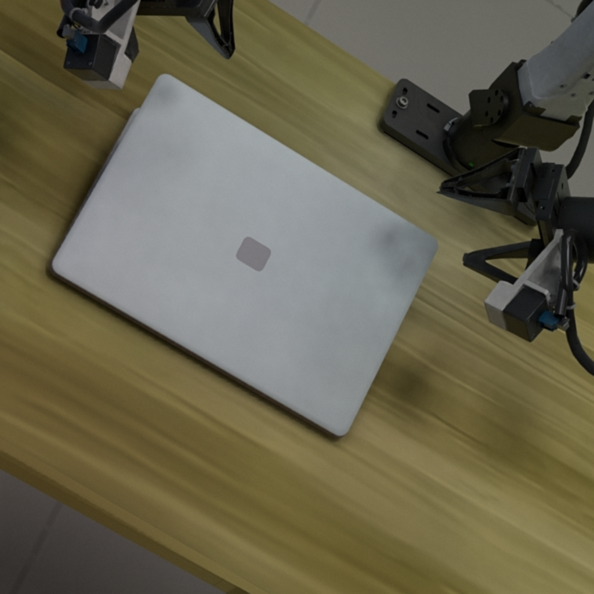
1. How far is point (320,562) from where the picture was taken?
About 1.42 m.
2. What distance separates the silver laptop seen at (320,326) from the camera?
About 1.48 m.
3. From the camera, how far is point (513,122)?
About 1.56 m.
